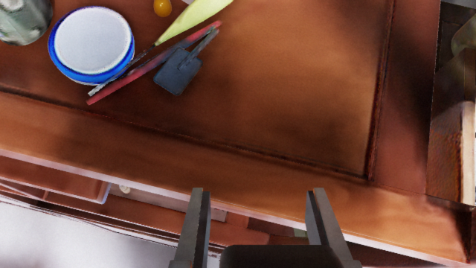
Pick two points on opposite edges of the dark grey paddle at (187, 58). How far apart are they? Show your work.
Real size ≈ 4.0 cm
Edge pixels: (164, 88), (206, 35)
Size in pixels = √((206 − 164)² + (88 − 35)²) = 68 px
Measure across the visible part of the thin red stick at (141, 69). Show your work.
Real size ≈ 9.2 cm
Edge pixels: (87, 103), (221, 20)
Size in pixels = √((221 − 87)² + (103 − 20)²) = 158 px
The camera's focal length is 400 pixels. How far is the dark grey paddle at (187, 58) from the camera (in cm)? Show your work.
Depth = focal length × real size / size in pixels = 400 × 4.0 / 68 = 23.5 cm
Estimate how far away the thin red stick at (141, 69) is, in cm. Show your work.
Depth = focal length × real size / size in pixels = 400 × 9.2 / 158 = 23.3 cm
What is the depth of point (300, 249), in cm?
7.9
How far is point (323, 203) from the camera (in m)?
0.154
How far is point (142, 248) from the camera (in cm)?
143.5
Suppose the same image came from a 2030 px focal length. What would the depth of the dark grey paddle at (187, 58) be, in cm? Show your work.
Depth = focal length × real size / size in pixels = 2030 × 4.0 / 68 = 119.4 cm
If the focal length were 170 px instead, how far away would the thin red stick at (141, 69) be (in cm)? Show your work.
Depth = focal length × real size / size in pixels = 170 × 9.2 / 158 = 9.9 cm
